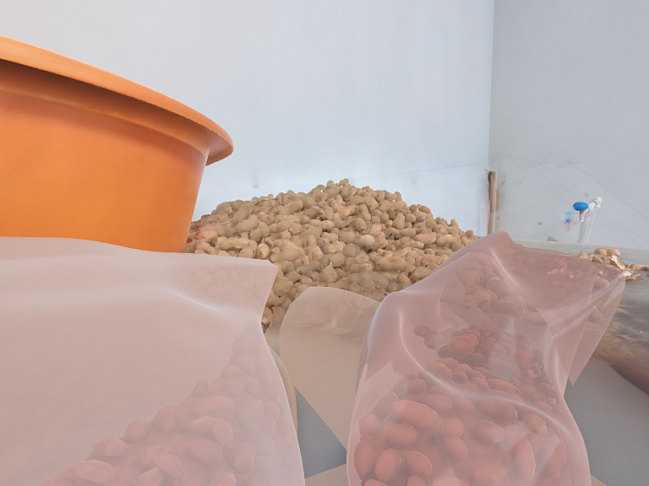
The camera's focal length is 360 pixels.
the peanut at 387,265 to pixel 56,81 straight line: 12.8 in
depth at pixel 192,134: 14.0 in
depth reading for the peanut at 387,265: 15.8 in
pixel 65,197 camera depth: 9.9 in
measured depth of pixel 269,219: 21.0 in
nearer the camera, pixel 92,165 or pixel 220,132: pixel 92,165
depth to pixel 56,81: 9.1 in
